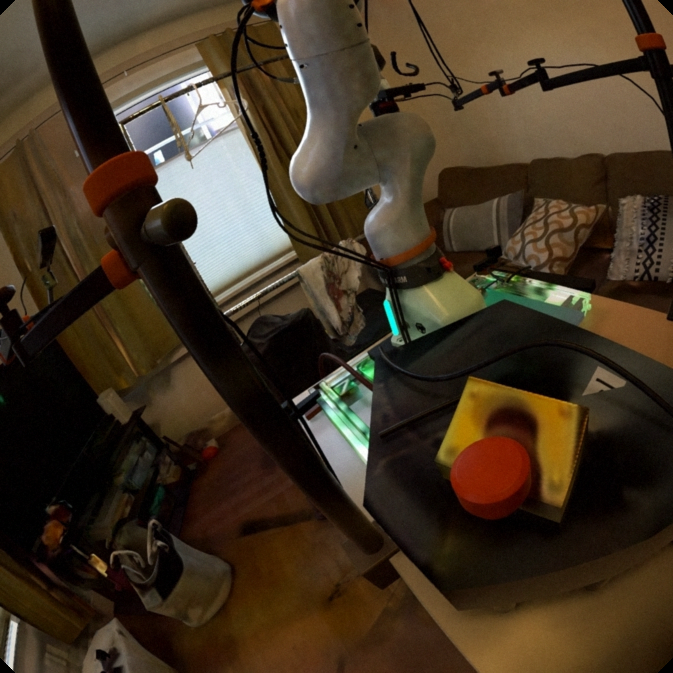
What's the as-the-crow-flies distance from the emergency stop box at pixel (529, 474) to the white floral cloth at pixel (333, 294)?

104.8 cm

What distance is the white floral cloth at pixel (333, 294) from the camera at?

114.0 cm

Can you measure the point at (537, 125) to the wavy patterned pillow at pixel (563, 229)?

96.1 cm

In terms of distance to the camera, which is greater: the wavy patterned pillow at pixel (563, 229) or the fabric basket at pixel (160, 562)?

the wavy patterned pillow

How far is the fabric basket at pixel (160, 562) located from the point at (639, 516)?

120.0 cm

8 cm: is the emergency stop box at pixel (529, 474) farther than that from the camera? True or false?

true

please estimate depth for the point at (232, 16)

132.3 cm

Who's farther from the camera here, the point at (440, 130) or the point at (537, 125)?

the point at (440, 130)

